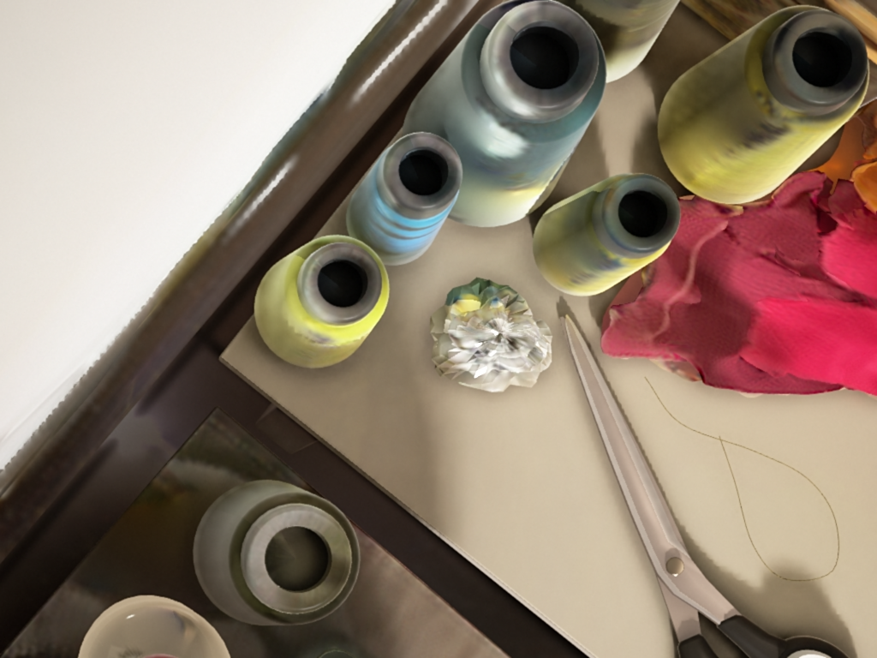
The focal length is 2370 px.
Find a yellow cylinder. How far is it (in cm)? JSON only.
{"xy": [333, 277], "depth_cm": 102.1}
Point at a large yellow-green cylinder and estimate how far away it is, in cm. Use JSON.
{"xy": [777, 69], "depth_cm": 97.6}
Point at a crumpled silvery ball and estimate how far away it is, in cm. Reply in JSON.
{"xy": [468, 329], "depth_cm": 111.2}
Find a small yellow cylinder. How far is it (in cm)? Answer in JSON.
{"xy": [603, 251], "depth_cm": 103.2}
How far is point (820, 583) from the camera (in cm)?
115.4
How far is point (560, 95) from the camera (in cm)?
95.7
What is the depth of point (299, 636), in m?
1.167
